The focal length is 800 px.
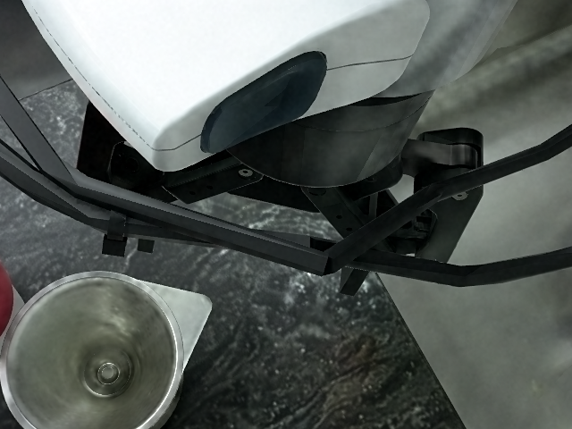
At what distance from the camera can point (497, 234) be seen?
76.9cm

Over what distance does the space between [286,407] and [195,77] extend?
430mm

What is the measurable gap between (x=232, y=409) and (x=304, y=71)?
422mm

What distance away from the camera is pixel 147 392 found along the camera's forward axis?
0.50m

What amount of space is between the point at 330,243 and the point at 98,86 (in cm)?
6.2

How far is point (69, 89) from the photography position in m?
0.63

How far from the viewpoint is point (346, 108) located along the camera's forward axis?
216 mm

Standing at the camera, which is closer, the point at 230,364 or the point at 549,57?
the point at 230,364

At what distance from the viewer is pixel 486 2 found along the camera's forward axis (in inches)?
7.15

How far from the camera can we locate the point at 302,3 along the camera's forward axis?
0.550 feet

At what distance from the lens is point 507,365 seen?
726mm

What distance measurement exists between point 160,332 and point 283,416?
0.12 meters

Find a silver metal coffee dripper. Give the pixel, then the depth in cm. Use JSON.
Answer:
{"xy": [103, 328], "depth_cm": 52.9}

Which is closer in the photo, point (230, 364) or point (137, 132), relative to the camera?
point (137, 132)

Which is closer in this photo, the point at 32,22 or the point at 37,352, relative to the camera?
the point at 37,352

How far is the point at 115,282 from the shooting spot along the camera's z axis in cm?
50.2

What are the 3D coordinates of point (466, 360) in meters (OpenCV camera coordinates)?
(0.164, 0.133, 0.724)

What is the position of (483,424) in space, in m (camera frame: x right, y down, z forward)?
(0.174, 0.185, 0.704)
